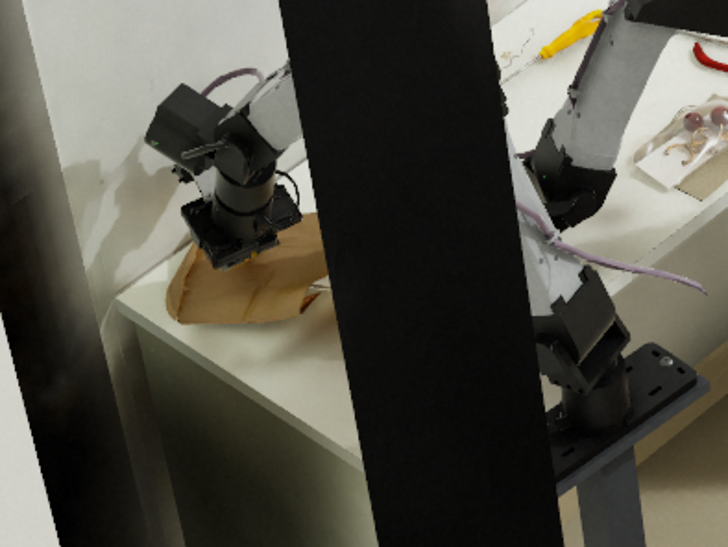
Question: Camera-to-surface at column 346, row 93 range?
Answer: Somewhere near 3.24 m.

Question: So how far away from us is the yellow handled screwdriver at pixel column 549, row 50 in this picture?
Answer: It's about 4.38 m away.

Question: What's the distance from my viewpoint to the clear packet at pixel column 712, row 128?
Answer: It's roughly 4.24 m from the lens.

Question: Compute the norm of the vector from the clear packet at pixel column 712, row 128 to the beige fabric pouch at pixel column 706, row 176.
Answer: 0.05 m

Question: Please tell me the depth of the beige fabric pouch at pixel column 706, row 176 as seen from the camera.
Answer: Around 4.22 m.

